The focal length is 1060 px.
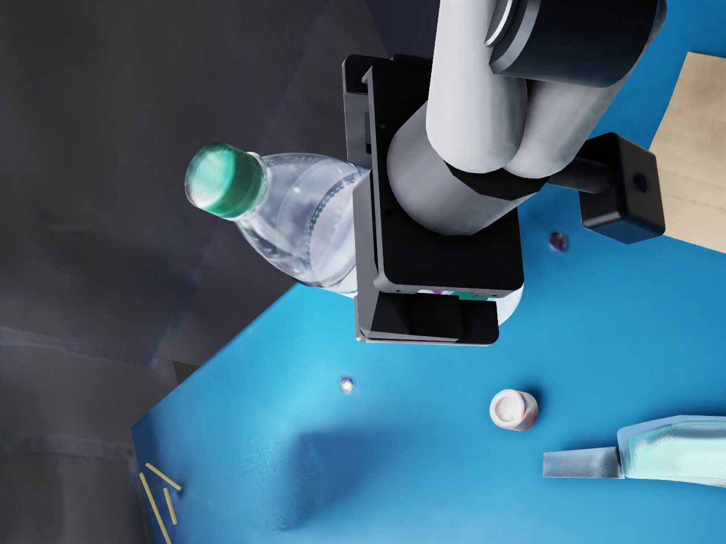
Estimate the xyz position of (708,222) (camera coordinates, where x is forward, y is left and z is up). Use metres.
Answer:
(0.549, -0.179, 0.025)

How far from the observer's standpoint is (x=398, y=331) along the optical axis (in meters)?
0.447

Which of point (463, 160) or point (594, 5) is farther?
point (463, 160)

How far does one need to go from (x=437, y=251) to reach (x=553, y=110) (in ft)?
0.272

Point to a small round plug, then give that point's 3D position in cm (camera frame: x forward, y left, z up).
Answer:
[525,409], at (58.2, -8.9, -7.6)

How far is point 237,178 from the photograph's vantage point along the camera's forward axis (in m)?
0.462

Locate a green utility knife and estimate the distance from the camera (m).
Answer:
[684,458], 0.511 m

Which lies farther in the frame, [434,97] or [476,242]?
[476,242]

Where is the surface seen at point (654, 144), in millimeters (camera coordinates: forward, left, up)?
(576, -158, 70)

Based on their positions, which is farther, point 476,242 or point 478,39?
point 476,242

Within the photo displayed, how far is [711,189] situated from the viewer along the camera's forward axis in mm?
552

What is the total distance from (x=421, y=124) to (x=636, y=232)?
0.417 ft

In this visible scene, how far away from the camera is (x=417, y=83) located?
0.463m

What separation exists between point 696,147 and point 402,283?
0.710 ft

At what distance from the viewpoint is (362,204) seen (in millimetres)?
458

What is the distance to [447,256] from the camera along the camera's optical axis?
0.444 meters

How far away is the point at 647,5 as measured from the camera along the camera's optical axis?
35.7 cm

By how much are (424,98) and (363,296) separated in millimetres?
91

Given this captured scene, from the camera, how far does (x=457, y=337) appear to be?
1.511 ft
